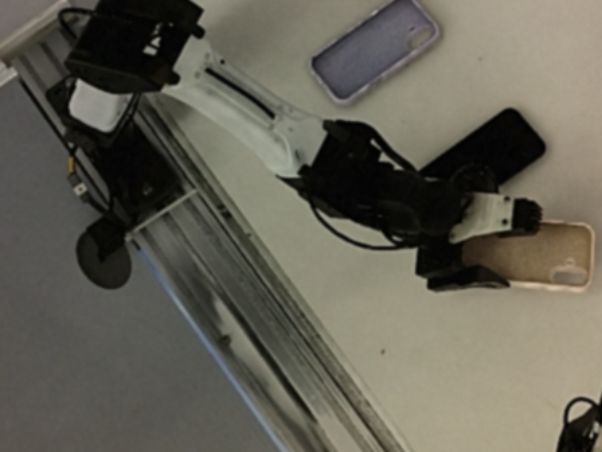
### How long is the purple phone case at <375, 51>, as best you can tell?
I'd put the purple phone case at <375, 51> at 15 centimetres.

